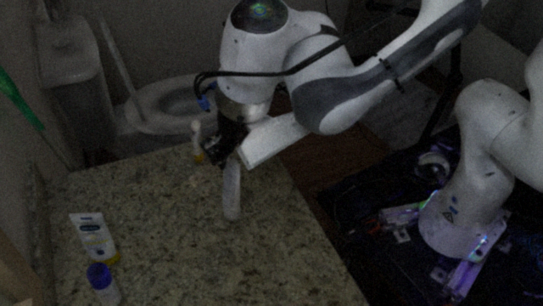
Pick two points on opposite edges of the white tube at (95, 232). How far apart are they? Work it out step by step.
Physical size: about 5.9 cm
Opposite edges: (80, 240), (107, 227)
Size in the image = sqrt((107 - 80)^2 + (240 - 227)^2) = 30 px
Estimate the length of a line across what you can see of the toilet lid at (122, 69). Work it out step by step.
Physical size: about 44.6 cm
Opposite edges: (95, 6), (145, 121)
Size in the image = sqrt((145 - 95)^2 + (121 - 6)^2) = 125 px
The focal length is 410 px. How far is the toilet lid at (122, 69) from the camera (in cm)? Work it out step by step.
Distance = focal length * physical size / size in the image = 410 * 44.6 / 125 = 146.3 cm
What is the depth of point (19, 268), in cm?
61.4
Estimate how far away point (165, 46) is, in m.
2.12
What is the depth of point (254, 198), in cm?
95.9
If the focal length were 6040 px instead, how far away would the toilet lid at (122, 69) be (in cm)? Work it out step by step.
Distance = focal length * physical size / size in the image = 6040 * 44.6 / 125 = 2155.1 cm
